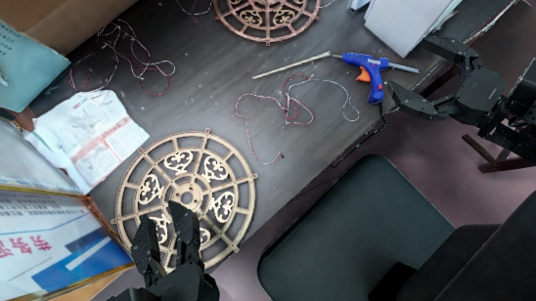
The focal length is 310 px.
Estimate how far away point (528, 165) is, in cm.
111.4
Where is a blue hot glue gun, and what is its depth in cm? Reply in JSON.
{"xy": [372, 67], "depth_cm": 69.4}
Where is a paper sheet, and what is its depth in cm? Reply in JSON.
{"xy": [97, 116], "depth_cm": 64.8}
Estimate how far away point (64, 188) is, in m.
0.559
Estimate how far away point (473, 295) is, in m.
0.237
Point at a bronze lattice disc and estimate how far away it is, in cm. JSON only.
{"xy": [200, 194], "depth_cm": 60.5}
